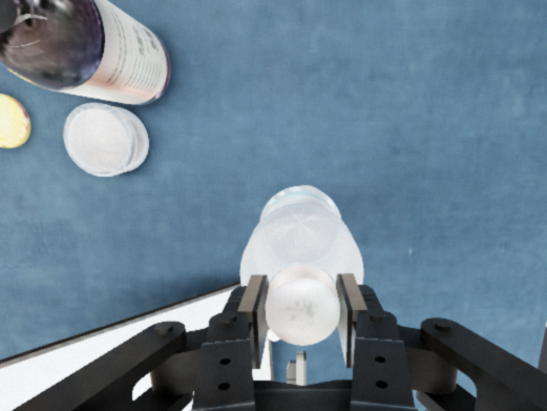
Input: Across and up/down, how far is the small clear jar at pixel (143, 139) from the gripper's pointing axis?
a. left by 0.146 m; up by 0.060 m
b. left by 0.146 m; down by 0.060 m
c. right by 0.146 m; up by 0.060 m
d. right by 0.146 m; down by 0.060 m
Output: a
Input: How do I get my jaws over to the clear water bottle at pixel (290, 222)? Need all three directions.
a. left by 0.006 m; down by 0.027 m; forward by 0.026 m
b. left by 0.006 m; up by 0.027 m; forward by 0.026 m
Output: b
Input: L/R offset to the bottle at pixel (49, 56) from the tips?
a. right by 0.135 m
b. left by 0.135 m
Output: b
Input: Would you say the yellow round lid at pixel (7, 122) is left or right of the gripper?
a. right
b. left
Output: b
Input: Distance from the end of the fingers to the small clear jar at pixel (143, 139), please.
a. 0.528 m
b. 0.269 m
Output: b
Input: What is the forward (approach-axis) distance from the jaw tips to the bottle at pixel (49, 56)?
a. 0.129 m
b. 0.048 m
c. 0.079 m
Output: c
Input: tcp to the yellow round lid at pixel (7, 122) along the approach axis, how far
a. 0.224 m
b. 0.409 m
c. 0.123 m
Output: a
